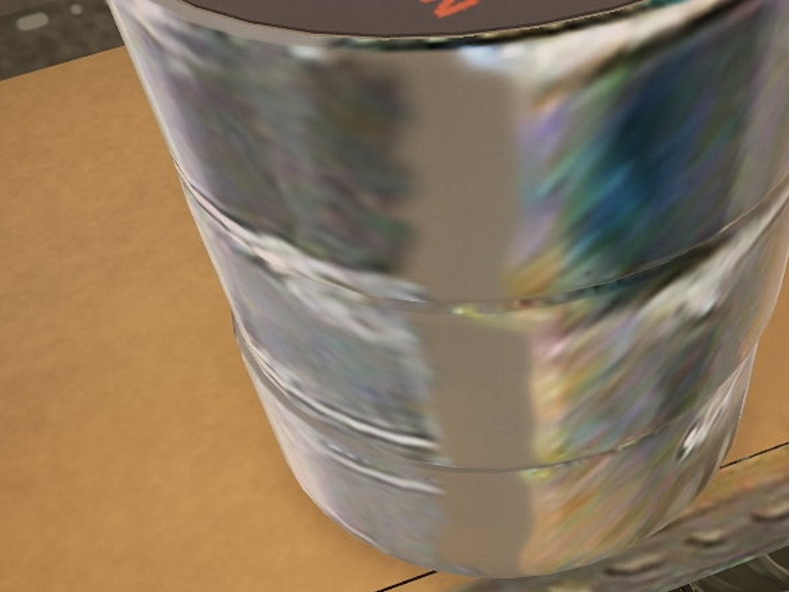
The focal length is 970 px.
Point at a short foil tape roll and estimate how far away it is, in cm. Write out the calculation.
Location: (539, 406)
Edge pixels: (240, 328), (780, 285)
Span in pixels = sqrt((780 - 240)^2 + (328 - 285)^2) = 542 px
Actual span: about 10.9 cm
Distance from the camera = focal length * actual span / span in pixels = 970 * 10.9 / 542 = 19.5 cm
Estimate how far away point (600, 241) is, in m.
0.155
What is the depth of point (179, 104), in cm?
15.6
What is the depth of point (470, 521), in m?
0.219
